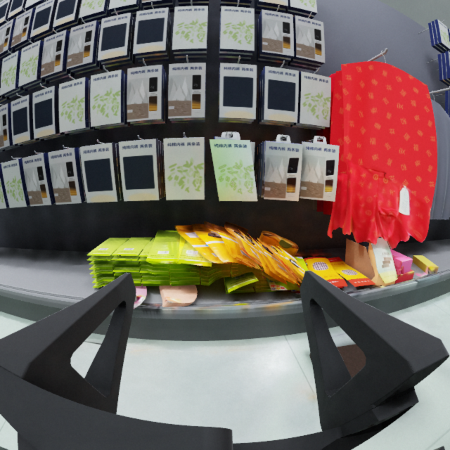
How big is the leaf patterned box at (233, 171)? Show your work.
True span ≈ 20.4 cm
Edge pixels: (229, 137), (238, 201)
Apparent span = sqrt((238 - 229)^2 + (201 - 137)^2) = 65 px
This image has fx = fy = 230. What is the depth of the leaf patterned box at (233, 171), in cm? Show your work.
Distance from the camera = focal length * true span / apparent span = 230 * 20.4 / 65 = 72.2 cm
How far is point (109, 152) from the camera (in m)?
0.645
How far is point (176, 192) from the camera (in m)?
0.718
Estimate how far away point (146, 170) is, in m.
0.682
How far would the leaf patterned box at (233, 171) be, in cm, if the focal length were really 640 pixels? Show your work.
Distance from the camera = focal length * true span / apparent span = 640 * 20.4 / 65 = 200.9 cm
